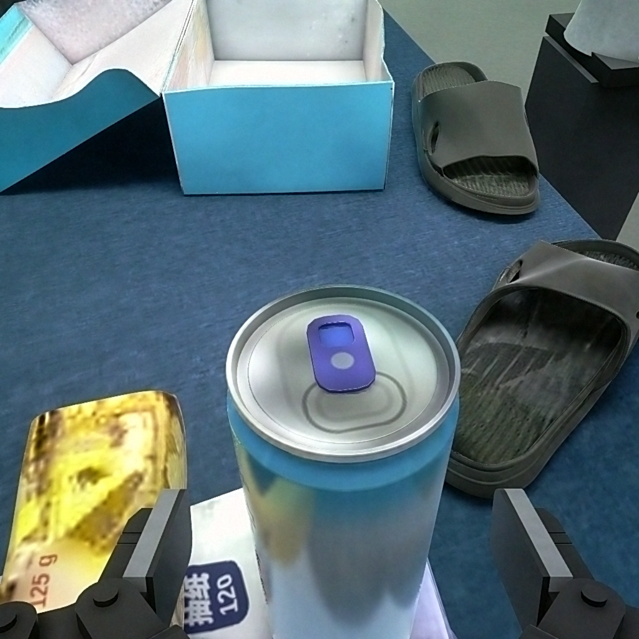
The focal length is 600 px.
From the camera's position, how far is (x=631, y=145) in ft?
2.688

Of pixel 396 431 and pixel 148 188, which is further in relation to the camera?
pixel 148 188

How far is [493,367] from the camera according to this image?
0.415m

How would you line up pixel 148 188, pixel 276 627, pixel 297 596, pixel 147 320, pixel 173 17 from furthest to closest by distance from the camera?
pixel 173 17
pixel 148 188
pixel 147 320
pixel 276 627
pixel 297 596

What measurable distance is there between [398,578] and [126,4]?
75.3 centimetres

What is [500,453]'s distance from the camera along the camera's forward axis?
36.2 cm

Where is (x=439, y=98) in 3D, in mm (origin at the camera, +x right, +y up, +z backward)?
(120, 221, -598)

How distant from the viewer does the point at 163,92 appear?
19.84 inches

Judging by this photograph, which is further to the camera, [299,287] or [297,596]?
[299,287]

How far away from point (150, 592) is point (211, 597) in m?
0.120

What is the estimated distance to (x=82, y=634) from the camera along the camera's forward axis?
0.120 metres

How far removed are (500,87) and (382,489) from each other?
553mm

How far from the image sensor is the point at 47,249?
521mm

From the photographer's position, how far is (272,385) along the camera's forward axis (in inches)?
5.33

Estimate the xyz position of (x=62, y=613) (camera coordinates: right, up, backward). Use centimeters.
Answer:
(-5.4, -6.2, -12.6)

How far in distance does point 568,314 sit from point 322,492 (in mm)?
380

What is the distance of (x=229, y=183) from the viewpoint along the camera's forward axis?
565 mm
